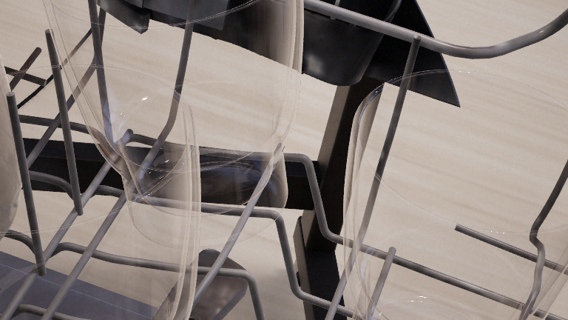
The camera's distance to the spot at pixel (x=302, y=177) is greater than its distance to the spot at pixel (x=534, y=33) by 748 millimeters.
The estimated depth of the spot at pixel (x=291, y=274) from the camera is 651 millimeters.
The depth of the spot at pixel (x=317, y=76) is 663 millimeters.
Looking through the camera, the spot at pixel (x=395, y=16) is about 664 millimeters away.
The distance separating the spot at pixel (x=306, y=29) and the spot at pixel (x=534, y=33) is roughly 91 millimeters.
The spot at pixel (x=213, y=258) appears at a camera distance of 725 millimeters.
